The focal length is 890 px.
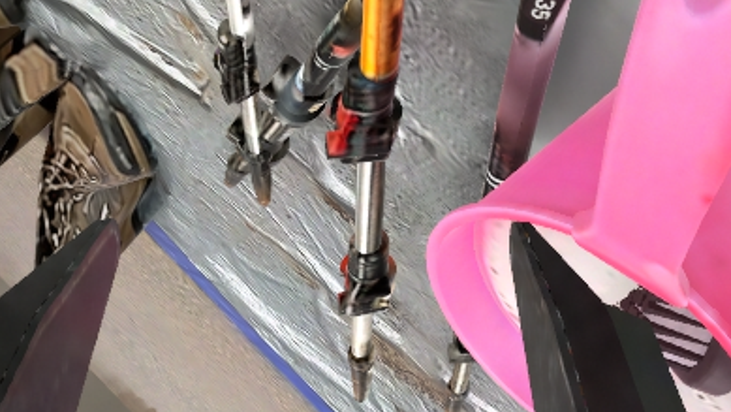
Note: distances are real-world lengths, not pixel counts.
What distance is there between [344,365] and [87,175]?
0.315m

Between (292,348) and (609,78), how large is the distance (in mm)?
682

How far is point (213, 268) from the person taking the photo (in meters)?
0.992

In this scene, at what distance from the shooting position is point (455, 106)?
467mm

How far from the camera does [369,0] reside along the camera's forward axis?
0.341m

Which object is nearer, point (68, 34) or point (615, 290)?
point (615, 290)

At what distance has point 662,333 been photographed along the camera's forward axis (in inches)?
11.29

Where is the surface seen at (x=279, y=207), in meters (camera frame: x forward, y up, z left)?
(0.736, -0.001, 0.071)

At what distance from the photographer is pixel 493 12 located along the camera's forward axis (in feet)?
1.303

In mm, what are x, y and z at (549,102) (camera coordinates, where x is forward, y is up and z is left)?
(414, 48, -86)

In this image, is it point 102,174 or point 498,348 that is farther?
point 102,174

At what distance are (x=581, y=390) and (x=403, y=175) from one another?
456 millimetres

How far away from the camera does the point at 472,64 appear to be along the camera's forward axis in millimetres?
433

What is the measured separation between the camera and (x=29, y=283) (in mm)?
122

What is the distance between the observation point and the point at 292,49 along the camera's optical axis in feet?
1.781

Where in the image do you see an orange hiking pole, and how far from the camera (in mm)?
(357, 143), 391 mm

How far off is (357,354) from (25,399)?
0.460 metres
